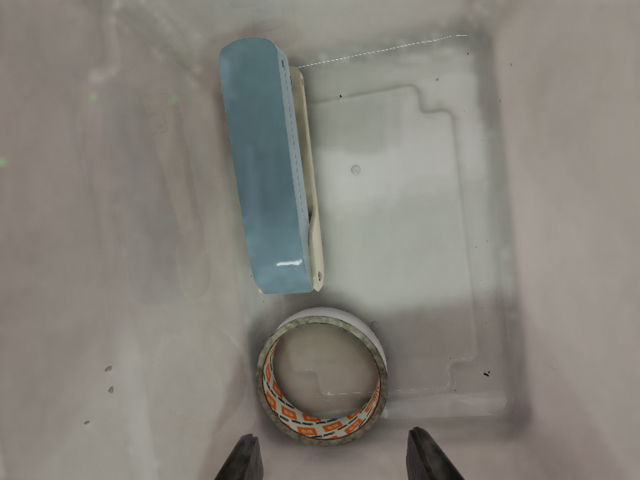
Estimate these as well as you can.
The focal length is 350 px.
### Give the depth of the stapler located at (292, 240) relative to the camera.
19.9 cm

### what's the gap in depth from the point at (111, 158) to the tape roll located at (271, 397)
9.6 cm

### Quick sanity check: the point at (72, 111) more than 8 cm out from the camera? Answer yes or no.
yes

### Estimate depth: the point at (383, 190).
24.4 cm

